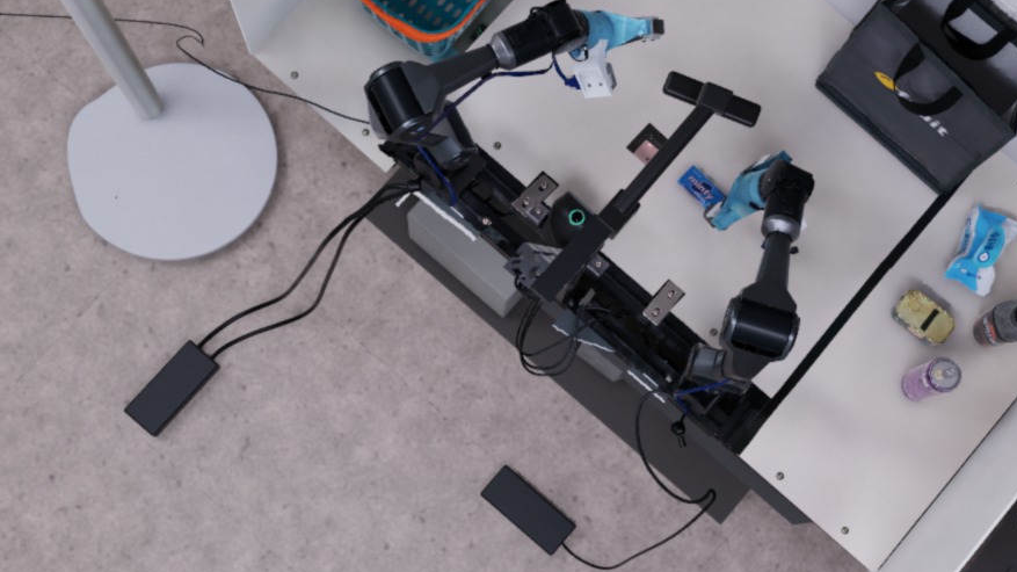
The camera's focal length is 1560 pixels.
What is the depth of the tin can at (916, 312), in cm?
258.3
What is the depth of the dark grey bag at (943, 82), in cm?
233.6
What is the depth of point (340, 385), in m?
3.332
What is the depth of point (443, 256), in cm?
289.5
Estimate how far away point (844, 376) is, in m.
2.618
